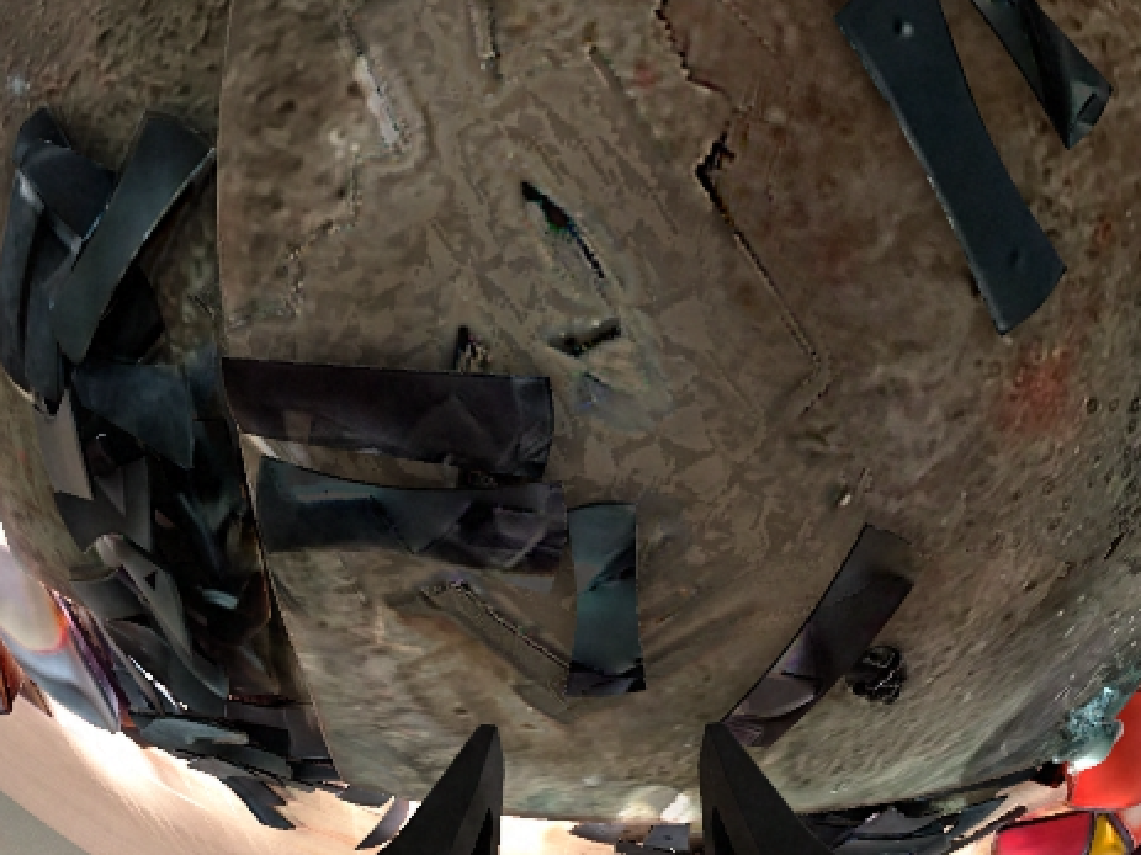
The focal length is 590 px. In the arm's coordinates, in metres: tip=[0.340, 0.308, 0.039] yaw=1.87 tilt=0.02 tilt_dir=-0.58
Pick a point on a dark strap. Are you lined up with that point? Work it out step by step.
Dark strap: pixel (597, 636)
Going straight down, the gripper lands at: (602, 669)
Error right in the picture ≈ -0.001 m
Error up in the picture ≈ 0.011 m
Picture right, in the arm's axes = (cos(yaw), sin(yaw)) = (cos(1.87), sin(1.87)) = (-0.295, 0.956)
Picture up, in the arm's axes = (-sin(yaw), cos(yaw)) = (-0.956, -0.295)
Move = error right · picture right + error up · picture up = -0.001 · (-0.295, 0.956) + 0.011 · (-0.956, -0.295) = (-0.010, -0.004) m
Target = tip + move = (0.340, 0.308) + (-0.010, -0.004) = (0.330, 0.304) m
Length of the move = √((-0.010)² + (-0.004)²) = 0.011 m
Lined up (within 0.02 m)? 0.011 < 0.02, so yes
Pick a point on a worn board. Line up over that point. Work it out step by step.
Worn board: pixel (595, 139)
Going straight down, the gripper lands at: (602, 669)
Error right in the picture ≈ -0.001 m
Error up in the picture ≈ 0.099 m
Picture right, in the arm's axes = (cos(yaw), sin(yaw)) = (cos(1.87), sin(1.87)) = (-0.295, 0.956)
Picture up, in the arm's axes = (-sin(yaw), cos(yaw)) = (-0.956, -0.295)
Move = error right · picture right + error up · picture up = -0.001 · (-0.295, 0.956) + 0.099 · (-0.956, -0.295) = (-0.094, -0.030) m
Target = tip + move = (0.340, 0.308) + (-0.094, -0.030) = (0.246, 0.278) m
Length of the move = √((-0.094)² + (-0.030)²) = 0.099 m
Lined up before the move (within 0.02 m)? 0.099 ≥ 0.02, so no
